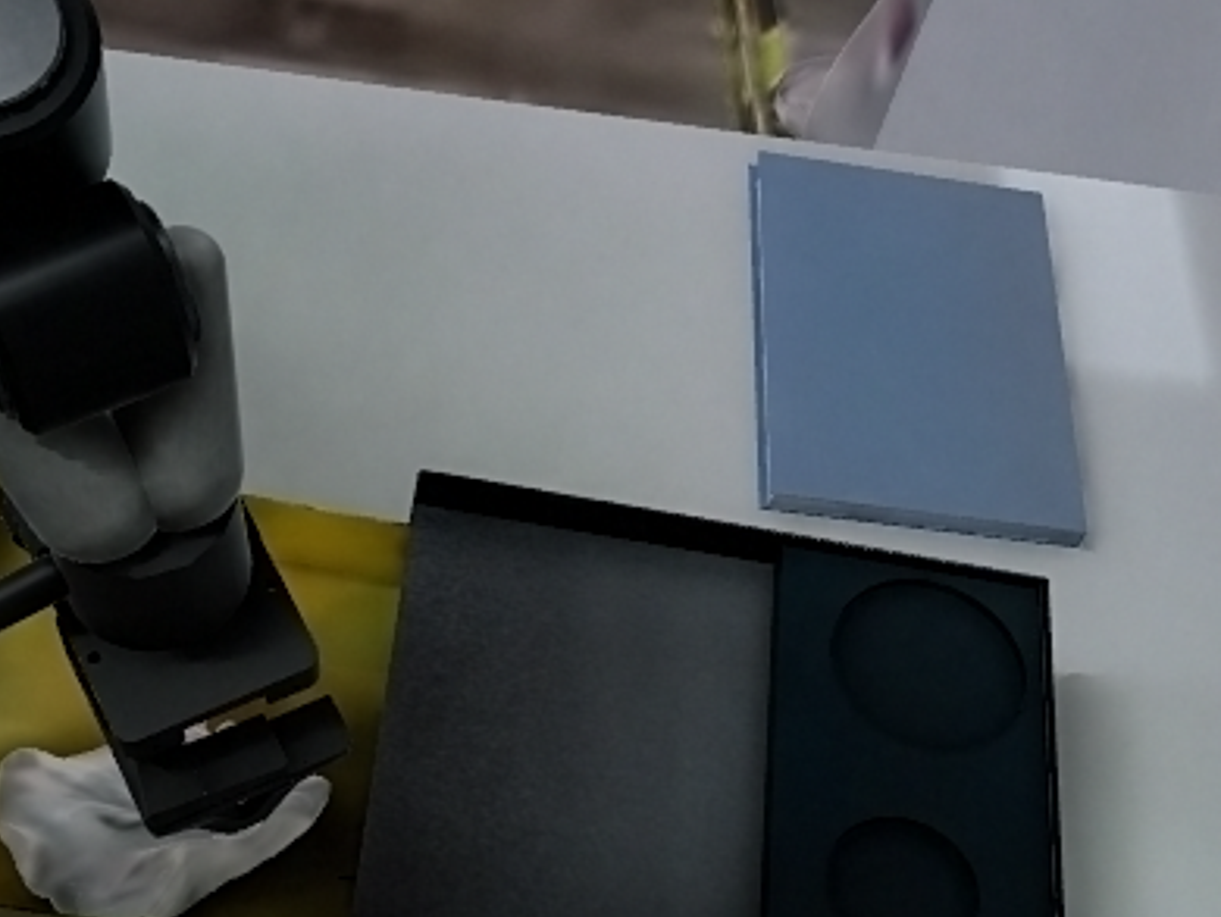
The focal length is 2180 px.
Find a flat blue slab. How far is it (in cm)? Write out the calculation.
Location: (943, 420)
Edges: (754, 354), (1061, 344)
Apparent span = √((1061 - 754)² + (354 - 344)²) = 307 px
Real span ≈ 14.9 cm
Depth = focal length × real span / apparent span = 2180 × 14.9 / 307 = 105.8 cm
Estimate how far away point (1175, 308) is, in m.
1.078
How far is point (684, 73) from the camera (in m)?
2.207
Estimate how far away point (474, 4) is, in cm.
220.2
